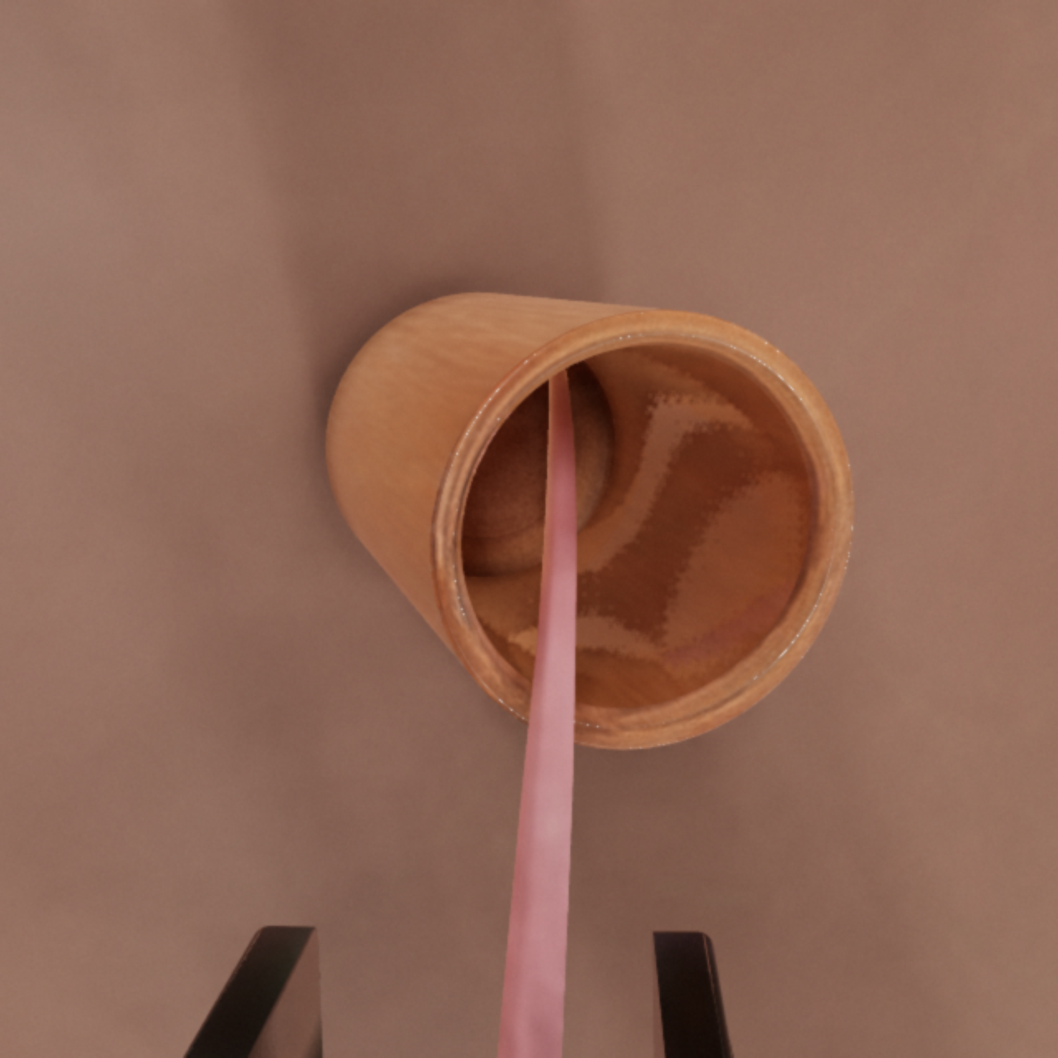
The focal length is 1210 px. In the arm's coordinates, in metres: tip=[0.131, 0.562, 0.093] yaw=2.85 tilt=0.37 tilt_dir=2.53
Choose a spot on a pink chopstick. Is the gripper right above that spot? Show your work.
Pink chopstick: at (548, 843)
Where the gripper would land: (308, 615)
Error right in the image: about 0.015 m
Error up in the image: about 0.009 m (measured in the arm's xy plane; from this camera angle, the point appears below the landing spot)
Image right, in the arm's axes = (cos(yaw), sin(yaw)) = (cos(2.85), sin(2.85)) = (-0.958, 0.287)
Image up, in the arm's axes = (-sin(yaw), cos(yaw)) = (-0.287, -0.958)
Move = error right * image right + error up * image up = 0.015 * (-0.958, 0.287) + 0.009 * (-0.287, -0.958) = (-0.017, -0.004) m
New position = tip + move = (0.131, 0.562) + (-0.017, -0.004) = (0.114, 0.558) m
Length of the move = sqrt((-0.017)^2 + (-0.004)^2) = 0.017 m
Lined up (within 0.02 m)? 0.017 < 0.02, so yes
